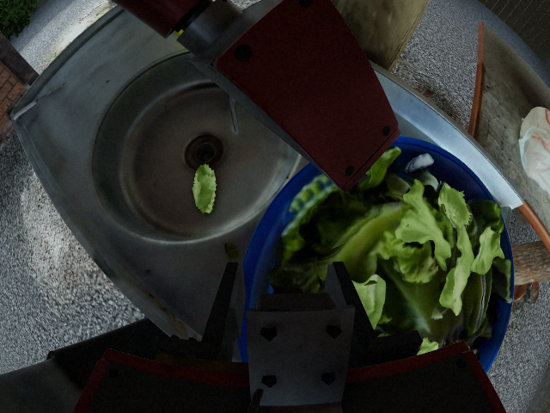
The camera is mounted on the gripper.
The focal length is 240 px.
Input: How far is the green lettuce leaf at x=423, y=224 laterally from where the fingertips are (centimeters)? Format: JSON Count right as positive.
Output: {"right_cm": 12.1}
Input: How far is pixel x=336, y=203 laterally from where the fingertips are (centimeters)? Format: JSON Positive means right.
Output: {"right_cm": 5.1}
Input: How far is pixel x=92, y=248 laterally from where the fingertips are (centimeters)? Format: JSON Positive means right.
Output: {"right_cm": -27.2}
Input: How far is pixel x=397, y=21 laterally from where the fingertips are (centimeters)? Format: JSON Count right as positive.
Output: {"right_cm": 17.9}
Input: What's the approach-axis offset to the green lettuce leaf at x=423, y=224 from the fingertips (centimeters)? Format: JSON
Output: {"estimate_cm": 4.3}
